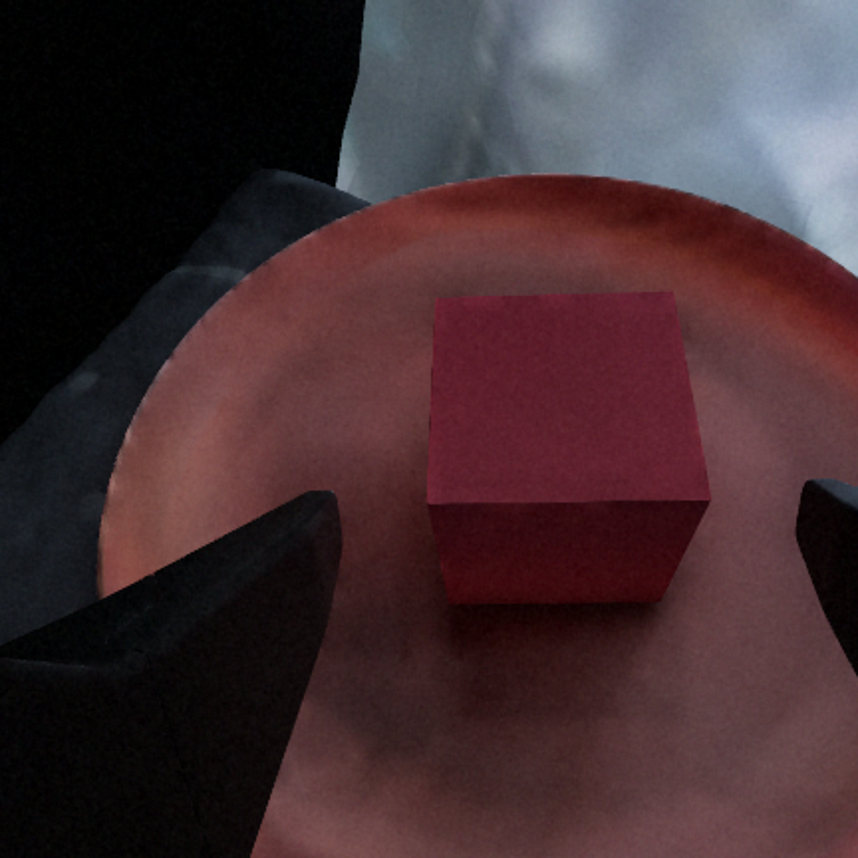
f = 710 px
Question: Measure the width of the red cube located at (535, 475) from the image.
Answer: ~5.0 centimeters

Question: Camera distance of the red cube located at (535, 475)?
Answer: ~12.7 centimeters

